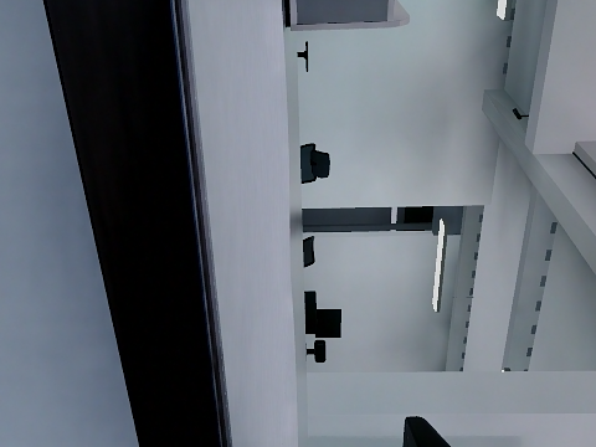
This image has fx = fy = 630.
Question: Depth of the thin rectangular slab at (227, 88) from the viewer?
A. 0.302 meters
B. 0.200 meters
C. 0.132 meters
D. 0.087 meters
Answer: D. 0.087 meters

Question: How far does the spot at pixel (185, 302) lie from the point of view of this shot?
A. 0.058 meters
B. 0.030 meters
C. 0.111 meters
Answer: C. 0.111 meters

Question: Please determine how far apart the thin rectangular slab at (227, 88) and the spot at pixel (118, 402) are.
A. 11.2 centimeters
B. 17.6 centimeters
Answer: A. 11.2 centimeters

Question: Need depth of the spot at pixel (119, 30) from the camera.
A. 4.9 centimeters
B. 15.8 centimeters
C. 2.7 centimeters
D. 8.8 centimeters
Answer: D. 8.8 centimeters

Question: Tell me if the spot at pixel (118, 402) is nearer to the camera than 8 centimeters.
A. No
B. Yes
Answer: A. No

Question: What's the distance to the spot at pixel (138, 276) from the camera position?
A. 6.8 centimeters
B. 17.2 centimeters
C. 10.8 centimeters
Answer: C. 10.8 centimeters

